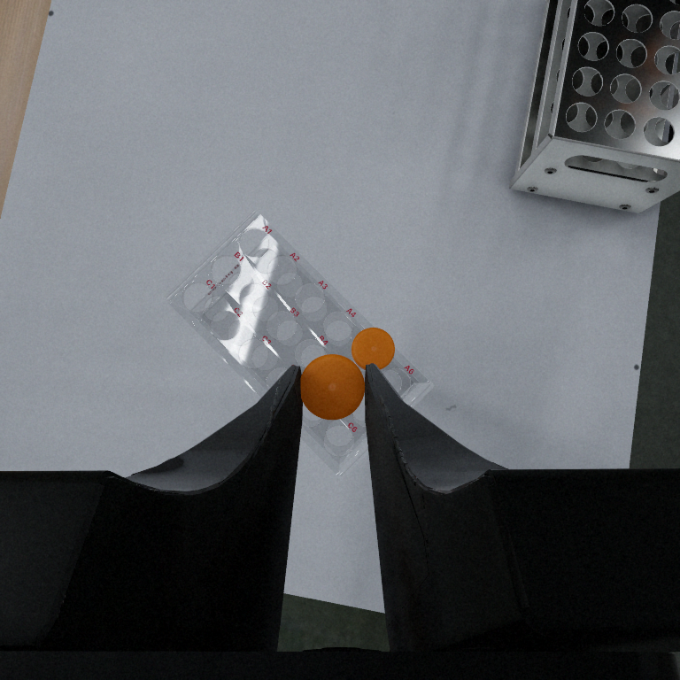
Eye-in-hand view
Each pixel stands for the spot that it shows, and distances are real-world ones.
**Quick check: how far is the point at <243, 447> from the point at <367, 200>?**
302mm

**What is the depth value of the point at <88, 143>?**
360mm

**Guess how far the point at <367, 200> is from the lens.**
356mm

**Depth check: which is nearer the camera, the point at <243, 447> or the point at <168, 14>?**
the point at <243, 447>

